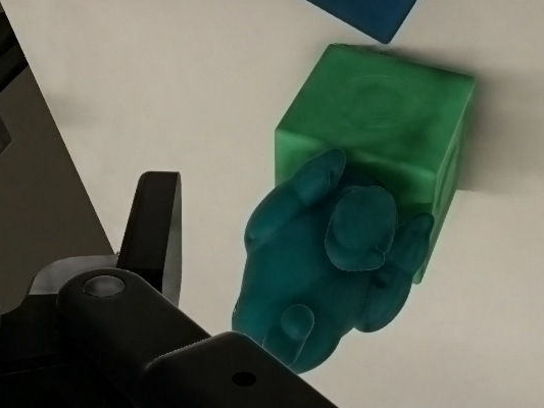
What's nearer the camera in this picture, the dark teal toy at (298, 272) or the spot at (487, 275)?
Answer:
dark teal toy at (298, 272)
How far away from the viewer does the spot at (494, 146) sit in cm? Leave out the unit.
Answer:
34.7
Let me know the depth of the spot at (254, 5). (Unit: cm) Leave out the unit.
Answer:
34.7
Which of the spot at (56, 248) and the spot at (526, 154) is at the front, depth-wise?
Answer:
spot at (526, 154)
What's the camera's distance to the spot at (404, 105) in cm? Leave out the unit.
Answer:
31.8
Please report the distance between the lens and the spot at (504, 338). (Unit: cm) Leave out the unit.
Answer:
41.5
